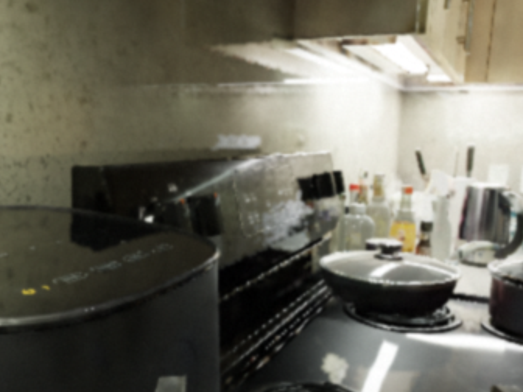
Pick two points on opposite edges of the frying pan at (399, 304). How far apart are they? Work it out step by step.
Actual size ≈ 21.7 cm
Edge pixels: (328, 289), (449, 299)
Size in the image = √((449 - 328)² + (299 - 289)²) = 121 px
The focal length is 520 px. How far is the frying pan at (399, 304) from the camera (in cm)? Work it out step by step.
Depth = focal length × actual size / size in the image = 520 × 21.7 / 121 = 93.3 cm
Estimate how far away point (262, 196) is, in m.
0.82
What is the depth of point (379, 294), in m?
0.91
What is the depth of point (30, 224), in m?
0.44
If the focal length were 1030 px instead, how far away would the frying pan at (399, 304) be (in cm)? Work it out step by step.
Depth = focal length × actual size / size in the image = 1030 × 21.7 / 121 = 184.7 cm
